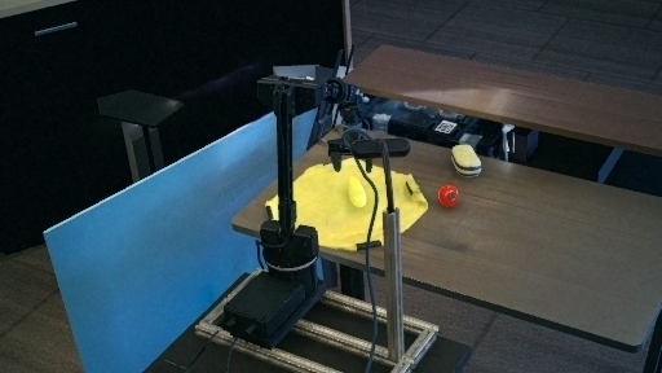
[INFO] the yellow toy banana at 356,198 or pixel 67,149 nearer camera: yellow toy banana at 356,198
[INFO] farther from lens, pixel 473,132 or pixel 79,162: pixel 79,162
[INFO] pixel 198,53 distance to camera (metres): 3.19
